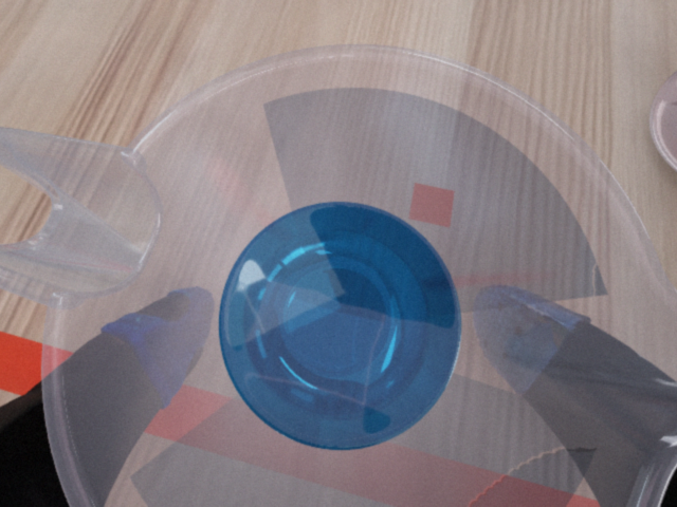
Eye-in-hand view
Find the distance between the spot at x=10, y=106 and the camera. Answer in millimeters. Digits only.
147

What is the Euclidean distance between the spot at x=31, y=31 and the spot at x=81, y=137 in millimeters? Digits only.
85

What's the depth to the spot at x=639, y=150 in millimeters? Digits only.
164

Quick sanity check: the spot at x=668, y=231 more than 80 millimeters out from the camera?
Yes.

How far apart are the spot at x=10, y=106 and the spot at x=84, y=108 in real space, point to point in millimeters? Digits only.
39

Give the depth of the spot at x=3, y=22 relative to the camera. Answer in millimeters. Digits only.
161

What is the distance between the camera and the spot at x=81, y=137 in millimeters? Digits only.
145

